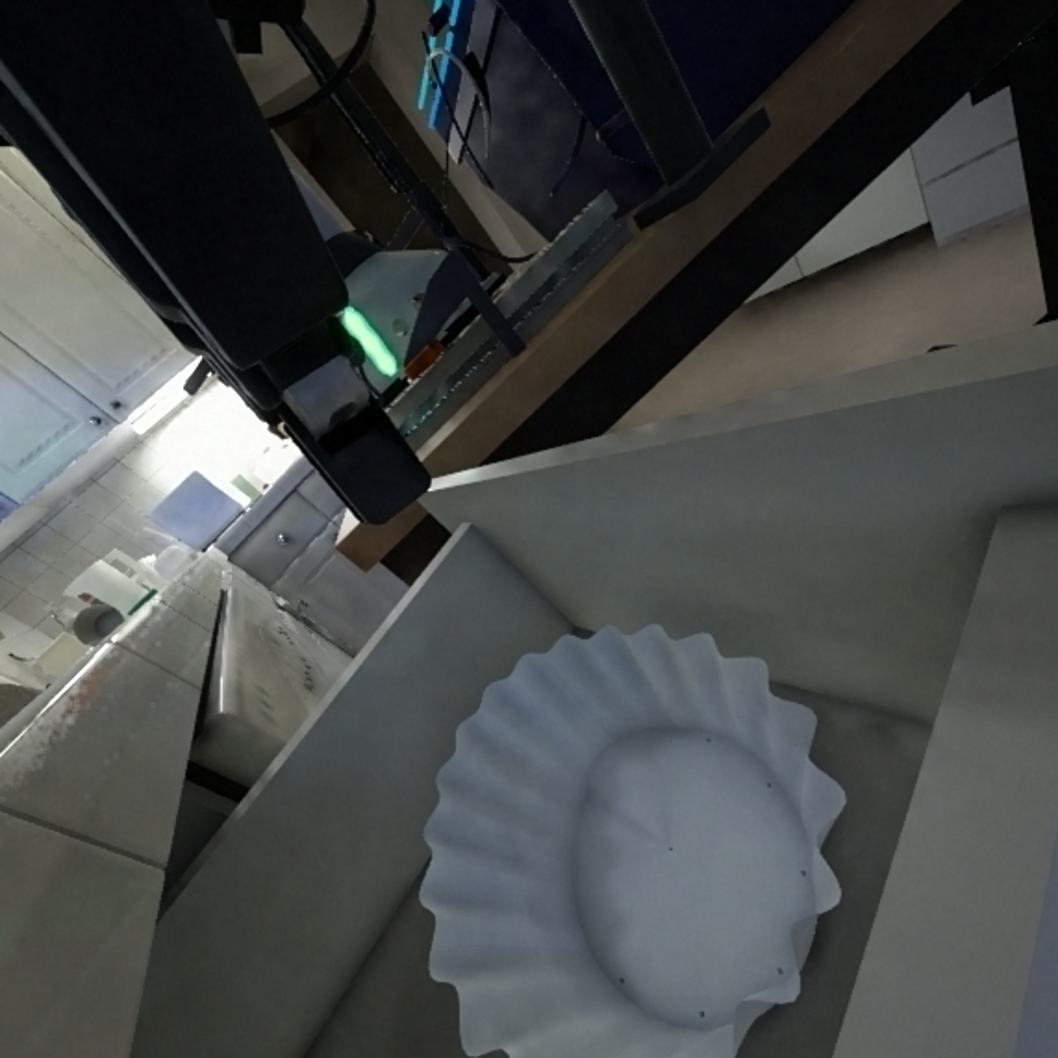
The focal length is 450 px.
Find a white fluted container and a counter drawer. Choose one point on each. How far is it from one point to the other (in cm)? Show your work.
White fluted container: at (690, 932), depth ≈ 14.4 cm
Counter drawer: at (282, 527), depth ≈ 153.2 cm
Gap in the image plane ≈ 83.3 cm
Depth gap = 153.2 - 14.4 = 138.8 cm
Straight-line distance = sqrt(gap in the image plane^2 + depth gap^2) = sqrt(83.3^2 + 138.8^2) = 161.9 cm
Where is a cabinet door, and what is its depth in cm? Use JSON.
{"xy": [17, 430], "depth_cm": 141.0}
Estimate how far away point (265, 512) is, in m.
1.479
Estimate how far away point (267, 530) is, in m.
1.509
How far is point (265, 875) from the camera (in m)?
0.198
